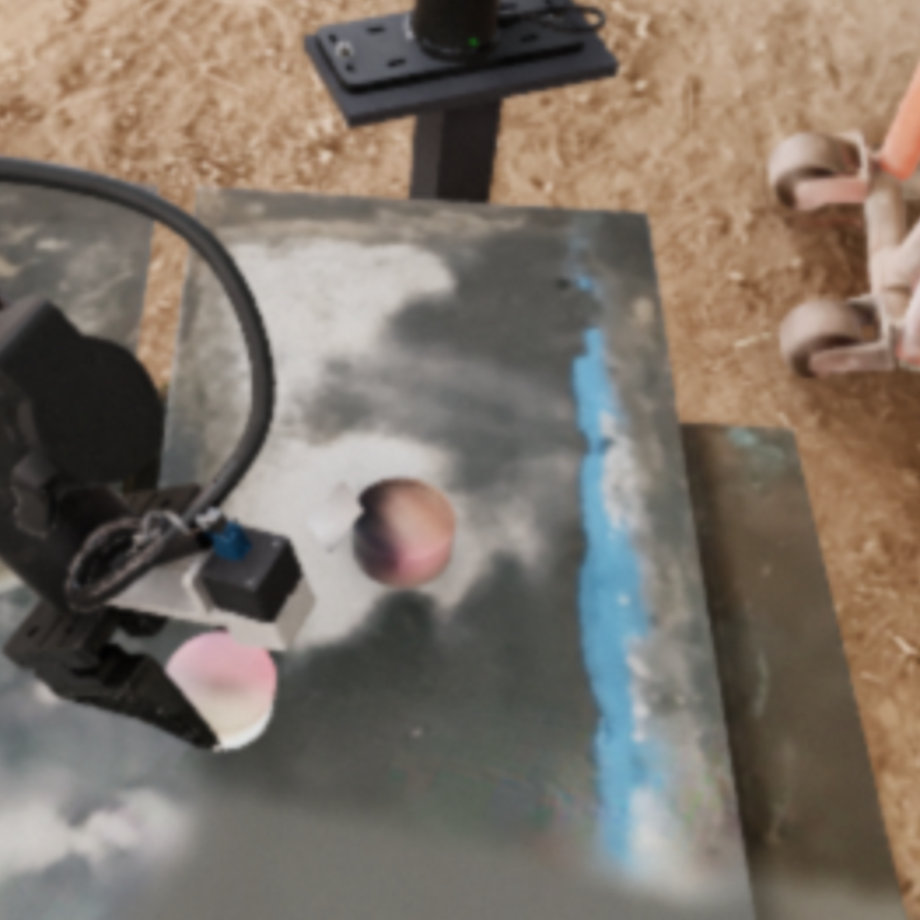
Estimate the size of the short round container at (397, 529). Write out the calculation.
Actual span: about 7.8 cm
Edges: (315, 531), (454, 531)
Span in pixels = 454 - 315 = 139 px
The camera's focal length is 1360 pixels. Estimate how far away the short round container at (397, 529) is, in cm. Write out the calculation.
Distance from the camera = focal length * actual span / span in pixels = 1360 * 7.8 / 139 = 76.3 cm
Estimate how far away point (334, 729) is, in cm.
72.6
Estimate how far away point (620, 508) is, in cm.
83.4
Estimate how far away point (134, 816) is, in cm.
68.5
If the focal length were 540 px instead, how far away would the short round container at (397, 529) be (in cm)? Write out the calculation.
Distance from the camera = focal length * actual span / span in pixels = 540 * 7.8 / 139 = 30.3 cm
